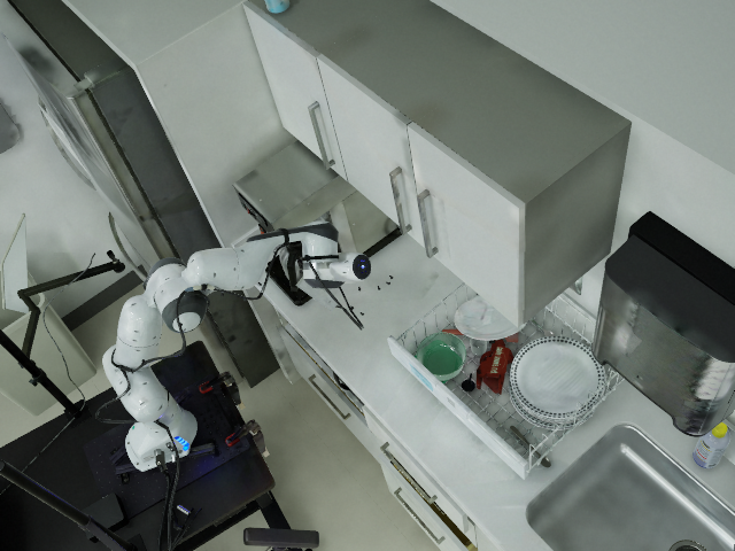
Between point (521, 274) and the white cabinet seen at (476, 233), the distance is 14cm.
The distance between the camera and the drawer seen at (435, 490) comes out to 227cm.
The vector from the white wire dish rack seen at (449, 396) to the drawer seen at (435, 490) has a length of 29cm.
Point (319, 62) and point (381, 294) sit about 92cm from each other.
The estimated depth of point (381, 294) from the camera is 260cm.
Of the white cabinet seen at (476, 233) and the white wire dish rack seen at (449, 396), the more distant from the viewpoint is the white wire dish rack.
